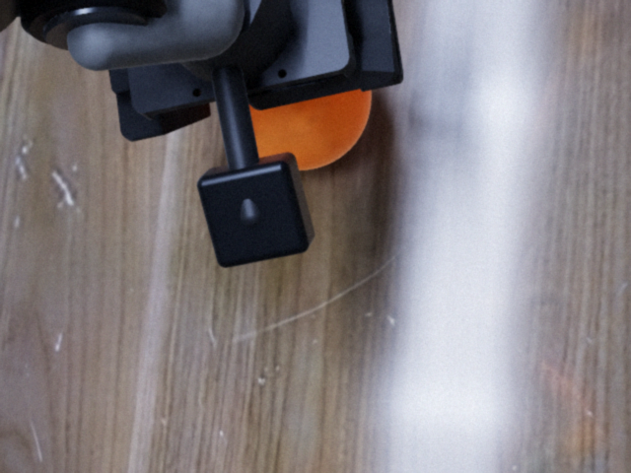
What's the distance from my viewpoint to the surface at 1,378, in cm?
95.5 centimetres
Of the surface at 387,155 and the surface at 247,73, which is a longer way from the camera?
the surface at 387,155
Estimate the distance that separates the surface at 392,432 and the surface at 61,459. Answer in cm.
17.7 centimetres
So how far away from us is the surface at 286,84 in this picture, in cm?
79.5 centimetres
